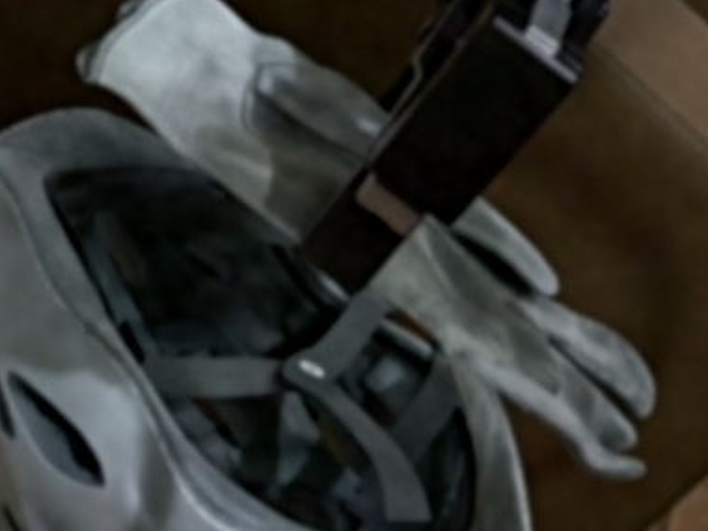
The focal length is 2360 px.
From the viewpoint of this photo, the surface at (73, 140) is 911 millimeters away.
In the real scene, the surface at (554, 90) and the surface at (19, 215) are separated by 302 millimeters, point to point.
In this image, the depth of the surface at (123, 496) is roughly 800 millimeters.
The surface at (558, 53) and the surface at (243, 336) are 424 millimeters apart.
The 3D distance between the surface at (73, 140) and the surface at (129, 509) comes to 174 millimeters.
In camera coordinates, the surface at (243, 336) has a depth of 980 millimeters.
